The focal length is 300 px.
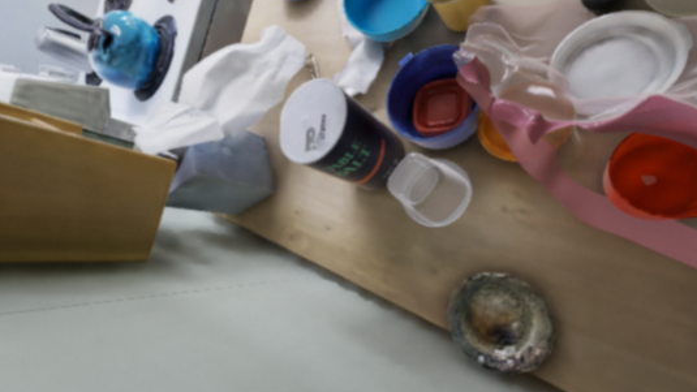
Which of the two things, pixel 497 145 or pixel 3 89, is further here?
pixel 3 89

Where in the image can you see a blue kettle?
(129,60)

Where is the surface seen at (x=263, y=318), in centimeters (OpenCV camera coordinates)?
(-7.5, 10.8, 26.6)

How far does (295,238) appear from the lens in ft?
1.525

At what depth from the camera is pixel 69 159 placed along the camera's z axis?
9.78 inches

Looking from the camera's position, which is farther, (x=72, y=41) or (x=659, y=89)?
(x=72, y=41)

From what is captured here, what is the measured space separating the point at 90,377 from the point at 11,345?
0.157ft

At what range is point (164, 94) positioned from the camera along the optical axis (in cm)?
76.1

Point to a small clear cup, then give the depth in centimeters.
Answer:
[418, 176], 29.1 centimeters

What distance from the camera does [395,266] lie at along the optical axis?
0.370 meters

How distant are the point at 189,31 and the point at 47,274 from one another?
2.280 ft

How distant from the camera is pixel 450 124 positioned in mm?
351

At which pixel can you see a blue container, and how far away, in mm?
[426,67], 361 mm

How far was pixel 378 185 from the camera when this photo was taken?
384 mm

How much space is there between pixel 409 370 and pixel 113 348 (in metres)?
0.208

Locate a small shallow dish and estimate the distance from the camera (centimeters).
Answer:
[503,322], 29.2 centimeters

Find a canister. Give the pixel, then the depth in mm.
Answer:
(355,150), 298 mm

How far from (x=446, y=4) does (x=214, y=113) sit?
33.5 centimetres

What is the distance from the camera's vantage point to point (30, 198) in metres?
0.236

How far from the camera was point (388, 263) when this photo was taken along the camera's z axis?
0.375 meters

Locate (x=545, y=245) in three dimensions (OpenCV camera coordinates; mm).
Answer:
(192, 49, 291)

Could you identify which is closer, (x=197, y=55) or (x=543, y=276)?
(x=543, y=276)

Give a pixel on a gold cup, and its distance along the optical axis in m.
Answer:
(467, 9), 0.331 m
